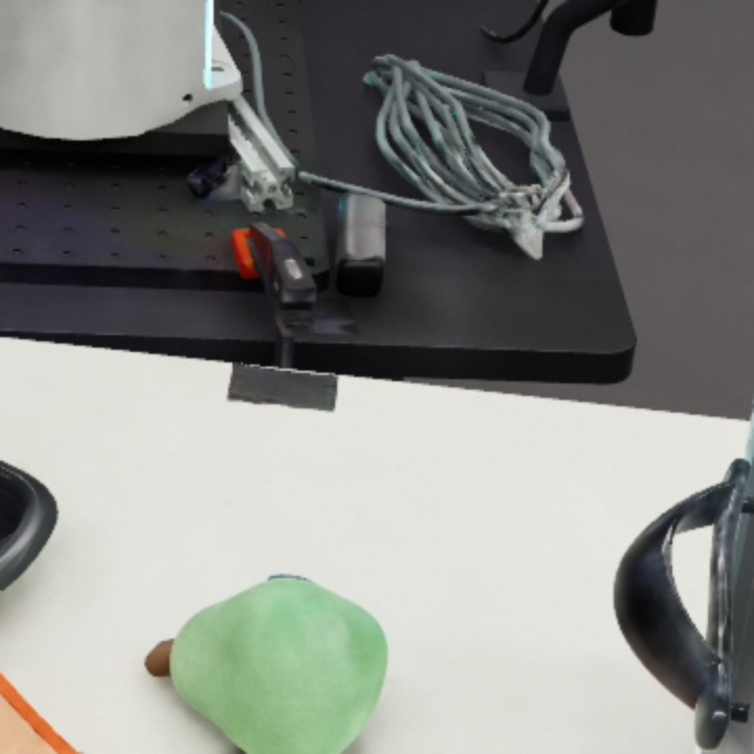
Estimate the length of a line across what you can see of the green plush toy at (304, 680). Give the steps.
Real size: about 7.3 cm
Opposite edges: (212, 605), (364, 728)
Apparent size = sqrt((364 - 212)^2 + (728 - 605)^2) = 196 px
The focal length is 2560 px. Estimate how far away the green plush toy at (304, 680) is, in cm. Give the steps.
Distance = focal length * real size / apparent size = 2560 * 7.3 / 196 = 95.3 cm
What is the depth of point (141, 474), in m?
1.119
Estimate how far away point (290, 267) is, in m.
1.283
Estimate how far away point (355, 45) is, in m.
1.625
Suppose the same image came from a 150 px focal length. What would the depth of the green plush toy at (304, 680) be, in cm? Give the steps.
Distance = focal length * real size / apparent size = 150 * 7.3 / 196 = 5.6 cm
